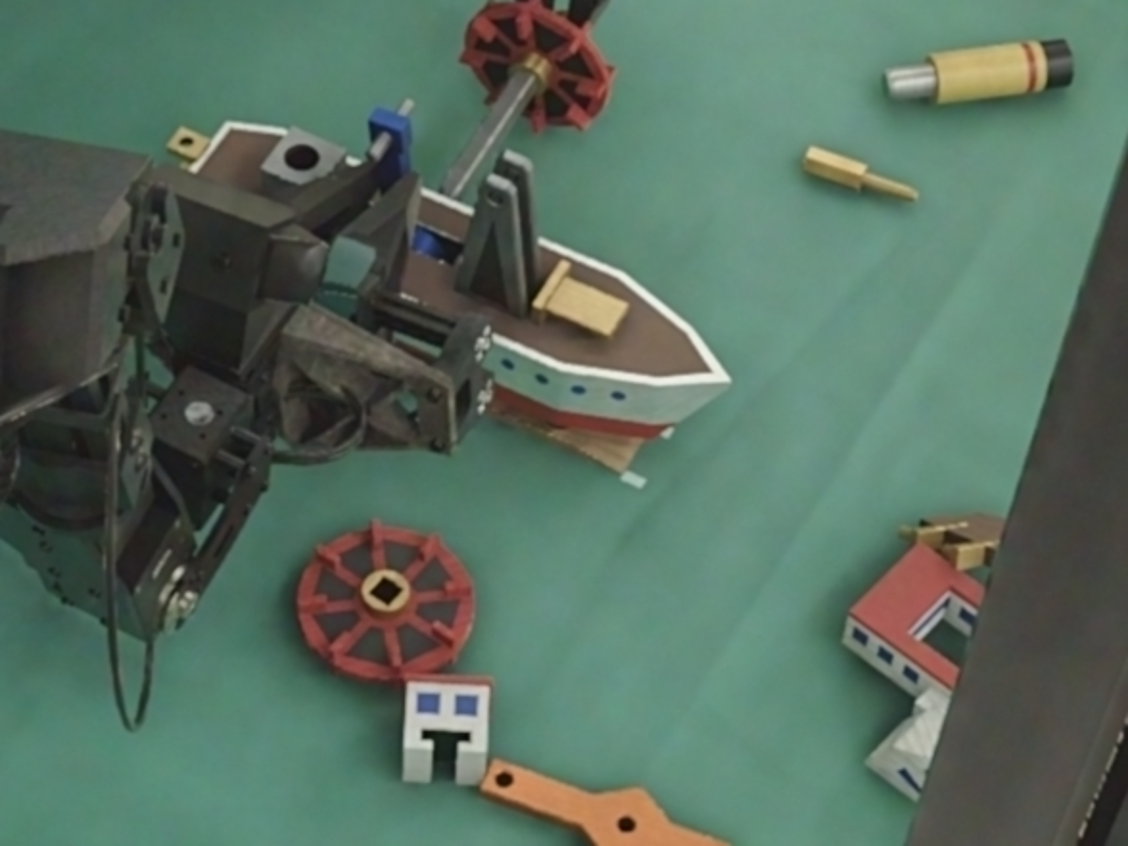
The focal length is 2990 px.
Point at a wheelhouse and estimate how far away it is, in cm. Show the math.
Location: (461, 703)
Opposite edges: (405, 727), (486, 731)
Size in the image = √((486 - 405)² + (731 - 727)²) = 81 px
True size ≈ 3.0 cm
Distance = focal length · true size / size in the image = 2990 · 3.0 / 81 = 110.7 cm
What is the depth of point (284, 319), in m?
1.087
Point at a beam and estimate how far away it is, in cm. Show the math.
Location: (651, 827)
Opposite edges: (479, 789), (699, 833)
Size in the image = √((699 - 479)² + (833 - 789)²) = 224 px
True size ≈ 8.2 cm
Distance = focal length · true size / size in the image = 2990 · 8.2 / 224 = 109.5 cm
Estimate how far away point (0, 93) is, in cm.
132.5
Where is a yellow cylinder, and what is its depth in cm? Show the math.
Location: (898, 83)
Opposite edges: (882, 85), (1074, 61)
Size in the image = √((1074 - 882)² + (85 - 61)²) = 193 px
True size ≈ 8.6 cm
Distance = focal length · true size / size in the image = 2990 · 8.6 / 193 = 133.2 cm
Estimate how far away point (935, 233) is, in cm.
128.4
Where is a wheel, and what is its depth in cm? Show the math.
Location: (444, 599)
Opposite edges: (299, 585), (471, 624)
Size in the image = √((471 - 299)² + (624 - 585)²) = 176 px
True size ≈ 6.8 cm
Distance = focal length · true size / size in the image = 2990 · 6.8 / 176 = 115.5 cm
